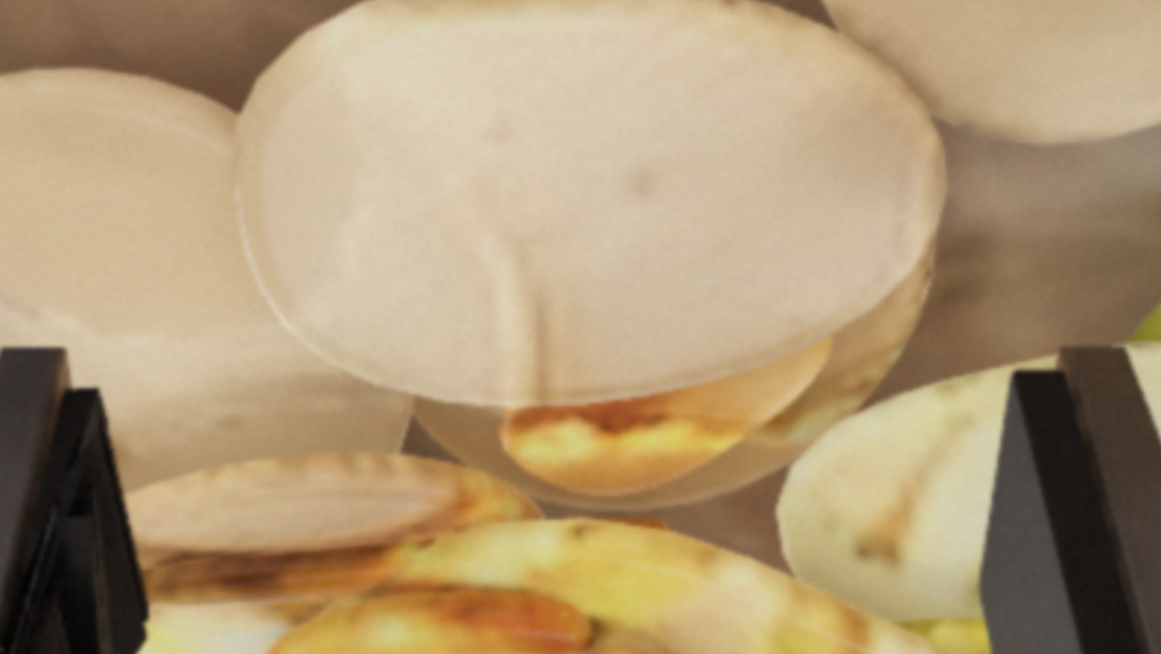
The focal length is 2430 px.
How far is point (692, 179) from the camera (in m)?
0.166
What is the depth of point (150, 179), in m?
0.170
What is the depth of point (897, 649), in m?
0.179
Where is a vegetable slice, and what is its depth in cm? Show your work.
Position in the image: (503, 255)
Endpoints: (233, 203), (944, 172)
Span in pixels = sqrt((944 - 233)^2 + (203 - 172)^2) = 712 px
Physical span ≈ 4.9 cm
Distance from the camera = focal length * physical span / span in pixels = 2430 * 4.9 / 712 = 16.7 cm
